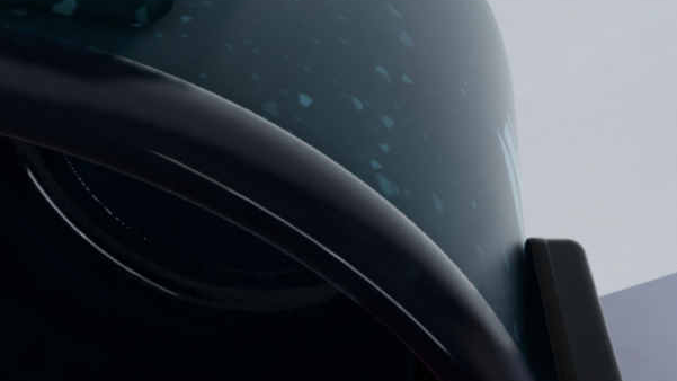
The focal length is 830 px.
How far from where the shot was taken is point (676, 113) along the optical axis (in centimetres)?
27.3

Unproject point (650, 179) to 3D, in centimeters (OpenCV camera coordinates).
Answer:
(11.4, -0.4, 29.6)

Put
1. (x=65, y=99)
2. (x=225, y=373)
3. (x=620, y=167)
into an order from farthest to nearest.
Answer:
1. (x=620, y=167)
2. (x=225, y=373)
3. (x=65, y=99)

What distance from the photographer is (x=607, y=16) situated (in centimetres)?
24.0

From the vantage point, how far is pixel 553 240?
90 mm

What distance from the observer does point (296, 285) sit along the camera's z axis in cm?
16.4

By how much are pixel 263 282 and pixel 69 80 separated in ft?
0.380

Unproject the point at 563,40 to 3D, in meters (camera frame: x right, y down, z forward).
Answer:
(0.068, -0.045, 0.245)

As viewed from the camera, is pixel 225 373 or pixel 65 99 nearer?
pixel 65 99

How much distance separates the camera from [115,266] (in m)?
0.165

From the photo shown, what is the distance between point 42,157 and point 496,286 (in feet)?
0.353

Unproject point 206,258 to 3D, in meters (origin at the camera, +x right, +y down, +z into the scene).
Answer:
(-0.025, 0.013, 0.164)

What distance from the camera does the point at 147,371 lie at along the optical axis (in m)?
0.155

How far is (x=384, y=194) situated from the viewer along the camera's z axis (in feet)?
0.208

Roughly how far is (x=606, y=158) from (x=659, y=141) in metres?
0.019

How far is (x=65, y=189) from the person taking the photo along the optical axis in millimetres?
159

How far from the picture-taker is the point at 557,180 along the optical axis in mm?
291

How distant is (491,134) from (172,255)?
0.088 metres

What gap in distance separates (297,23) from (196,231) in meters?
0.092

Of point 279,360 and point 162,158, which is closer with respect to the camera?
point 162,158

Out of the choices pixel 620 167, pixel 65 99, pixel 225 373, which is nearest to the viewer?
pixel 65 99
